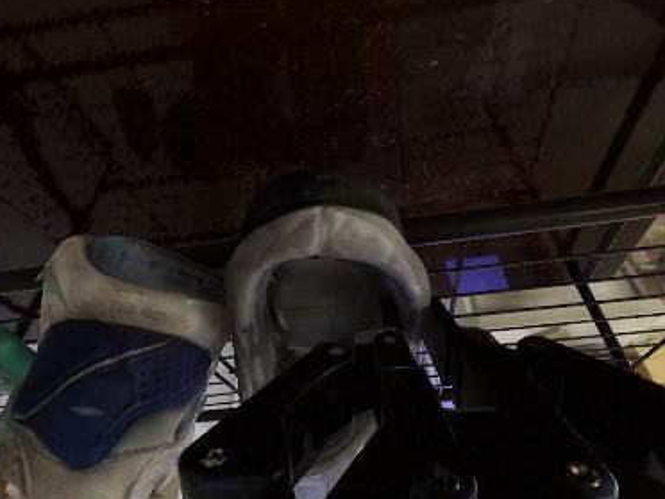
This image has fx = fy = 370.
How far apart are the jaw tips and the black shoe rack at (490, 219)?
2.5 in
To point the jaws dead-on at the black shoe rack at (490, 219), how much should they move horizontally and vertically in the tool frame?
right by 1.7 in, up by 1.7 in
